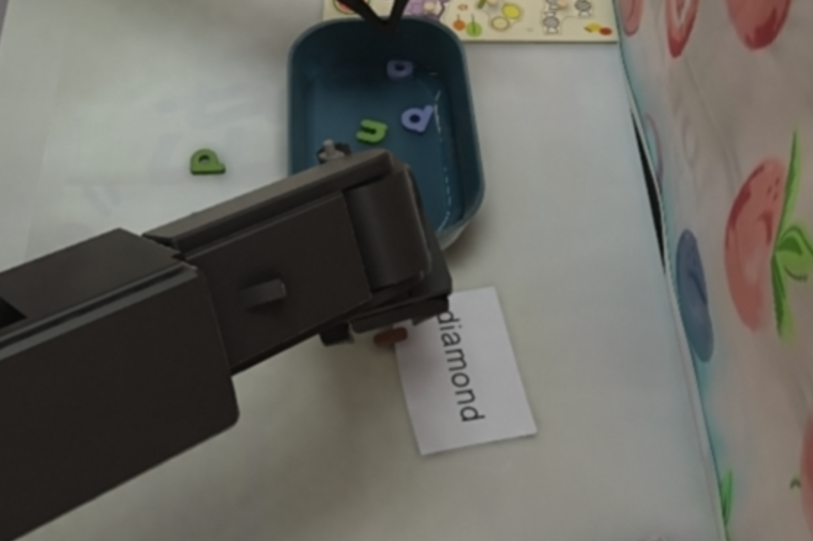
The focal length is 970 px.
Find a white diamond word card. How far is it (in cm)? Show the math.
Location: (455, 386)
Endpoints: (403, 390), (514, 357)
Size in pixels = √((514 − 403)² + (390 − 357)²) = 116 px
Real size ≈ 9.2 cm
Depth = focal length × real size / size in pixels = 970 × 9.2 / 116 = 76.9 cm
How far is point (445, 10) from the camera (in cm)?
98.3
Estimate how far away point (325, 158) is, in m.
0.715
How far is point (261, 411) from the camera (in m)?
0.748
